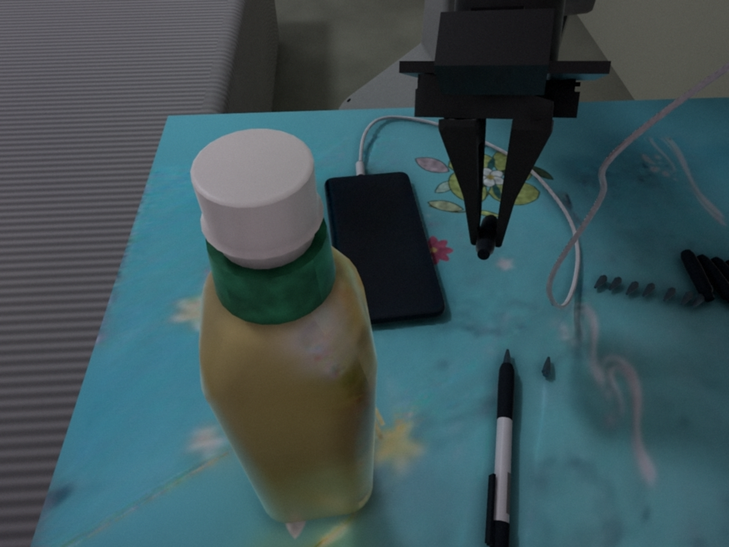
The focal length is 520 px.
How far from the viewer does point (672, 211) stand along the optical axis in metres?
0.493

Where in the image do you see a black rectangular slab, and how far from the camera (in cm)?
(356, 223), 46.9 cm

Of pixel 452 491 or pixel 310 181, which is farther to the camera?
pixel 452 491

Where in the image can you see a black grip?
[706,290]

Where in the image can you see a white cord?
(595, 207)

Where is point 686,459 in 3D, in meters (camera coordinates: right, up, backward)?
(0.213, -0.123, -0.345)

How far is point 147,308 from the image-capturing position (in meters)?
0.422

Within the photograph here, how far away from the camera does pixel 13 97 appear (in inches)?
40.93

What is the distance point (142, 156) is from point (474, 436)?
0.801m

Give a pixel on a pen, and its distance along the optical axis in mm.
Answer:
(500, 490), 322 mm

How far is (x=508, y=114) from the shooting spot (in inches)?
10.44

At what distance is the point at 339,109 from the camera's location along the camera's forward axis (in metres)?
1.198

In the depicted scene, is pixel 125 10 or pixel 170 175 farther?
pixel 125 10

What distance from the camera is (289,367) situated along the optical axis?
18.2 centimetres

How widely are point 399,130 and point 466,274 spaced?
0.209 m

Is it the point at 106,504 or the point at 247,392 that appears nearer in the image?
the point at 247,392

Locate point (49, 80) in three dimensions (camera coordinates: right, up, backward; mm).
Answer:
(-650, 398, -1078)

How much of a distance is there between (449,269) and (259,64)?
129.7 cm

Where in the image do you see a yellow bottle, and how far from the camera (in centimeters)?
(294, 413), 19.9 centimeters

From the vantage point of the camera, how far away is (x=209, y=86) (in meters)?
1.064

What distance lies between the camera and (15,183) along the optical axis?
878 mm
